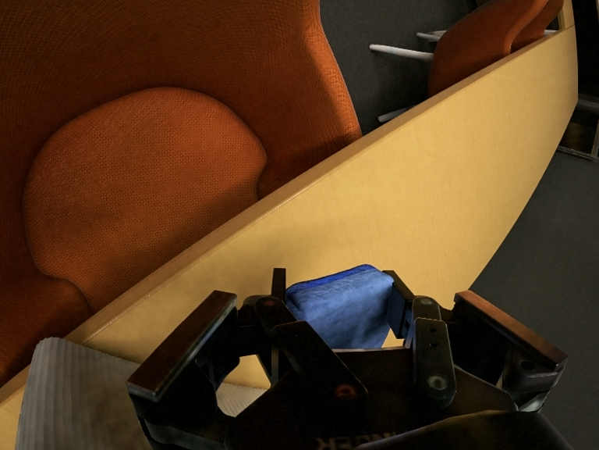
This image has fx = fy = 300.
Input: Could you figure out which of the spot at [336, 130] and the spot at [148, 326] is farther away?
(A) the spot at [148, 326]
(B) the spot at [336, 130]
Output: B
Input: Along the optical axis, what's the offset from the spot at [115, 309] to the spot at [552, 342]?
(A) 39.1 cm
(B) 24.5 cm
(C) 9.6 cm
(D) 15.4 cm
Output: B
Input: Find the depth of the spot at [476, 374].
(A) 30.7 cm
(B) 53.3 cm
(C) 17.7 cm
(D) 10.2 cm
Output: D
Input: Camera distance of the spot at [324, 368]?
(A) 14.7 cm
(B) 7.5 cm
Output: B
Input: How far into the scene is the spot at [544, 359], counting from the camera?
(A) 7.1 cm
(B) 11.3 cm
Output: A
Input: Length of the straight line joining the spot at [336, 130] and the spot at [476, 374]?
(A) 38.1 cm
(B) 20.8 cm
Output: A
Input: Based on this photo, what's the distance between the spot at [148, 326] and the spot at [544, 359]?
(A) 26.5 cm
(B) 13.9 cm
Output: A
